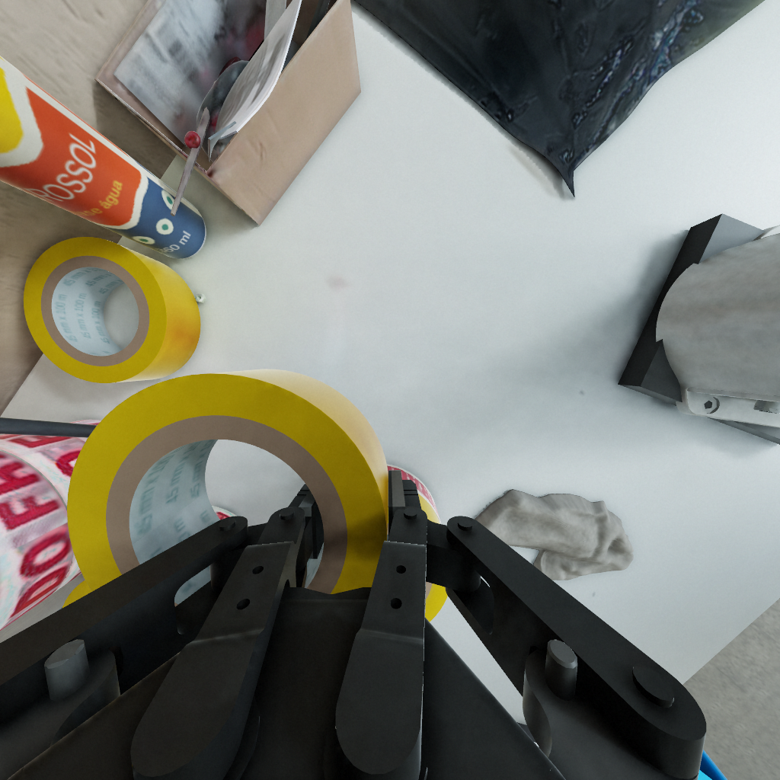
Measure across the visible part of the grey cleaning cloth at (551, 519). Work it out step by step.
Actual span: about 14.5 cm
Edges: (512, 489), (615, 570)
Span in the image = sqrt((615 - 512)^2 + (570 - 489)^2) = 131 px
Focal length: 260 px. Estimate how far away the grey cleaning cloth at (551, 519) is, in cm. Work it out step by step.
Distance = focal length * actual span / span in the image = 260 * 14.5 / 131 = 28.8 cm
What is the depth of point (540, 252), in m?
0.27
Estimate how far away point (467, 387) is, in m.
0.28
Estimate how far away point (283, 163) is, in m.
0.24
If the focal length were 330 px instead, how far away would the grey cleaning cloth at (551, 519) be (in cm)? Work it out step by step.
Distance = focal length * actual span / span in the image = 330 * 14.5 / 131 = 36.5 cm
